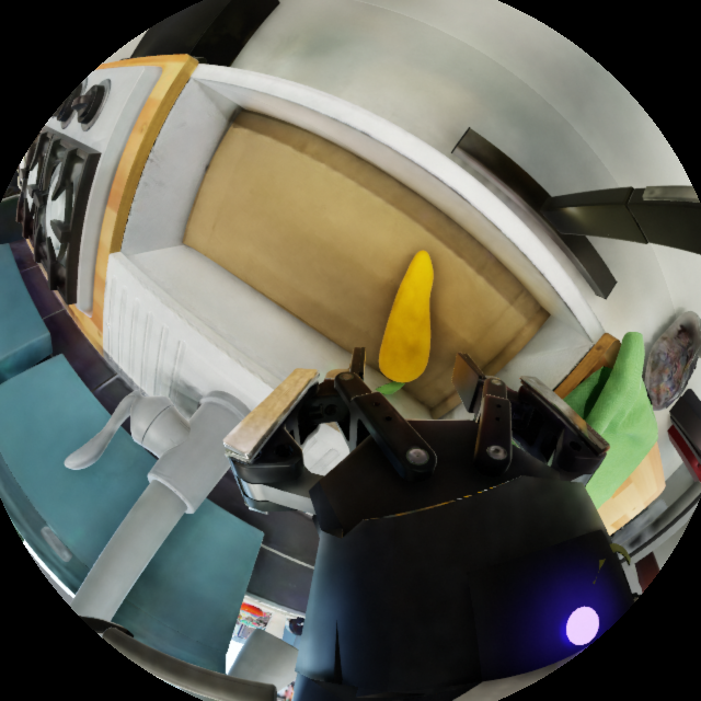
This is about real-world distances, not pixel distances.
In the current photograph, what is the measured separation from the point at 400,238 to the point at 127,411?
22.2 cm

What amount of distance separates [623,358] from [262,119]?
12.00 inches

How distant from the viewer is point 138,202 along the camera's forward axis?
0.132 metres

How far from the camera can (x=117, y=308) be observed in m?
0.155

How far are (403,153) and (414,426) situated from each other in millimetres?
122

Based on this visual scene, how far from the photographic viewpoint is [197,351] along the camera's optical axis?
153 millimetres

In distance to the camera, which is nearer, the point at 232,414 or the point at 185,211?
the point at 232,414

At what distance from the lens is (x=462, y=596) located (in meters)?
0.021

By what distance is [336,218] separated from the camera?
0.600ft

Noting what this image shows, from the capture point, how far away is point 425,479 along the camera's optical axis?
0.216 feet

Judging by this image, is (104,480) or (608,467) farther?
(608,467)

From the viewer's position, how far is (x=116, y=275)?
0.465ft

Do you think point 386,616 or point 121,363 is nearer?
point 386,616

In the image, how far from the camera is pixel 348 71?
1.383 feet

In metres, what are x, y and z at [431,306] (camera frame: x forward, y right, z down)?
(0.202, 0.065, -0.036)

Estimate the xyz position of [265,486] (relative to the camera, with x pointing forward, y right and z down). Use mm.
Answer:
(70, -26, 42)

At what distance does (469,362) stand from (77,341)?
0.362 metres

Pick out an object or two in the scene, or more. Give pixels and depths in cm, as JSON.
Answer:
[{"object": "faucet handle", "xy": [141, 414], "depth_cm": 11.4}, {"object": "gray faucet", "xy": [130, 533], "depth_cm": 7.0}, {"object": "toy carrot", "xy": [411, 306], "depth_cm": 18.0}]
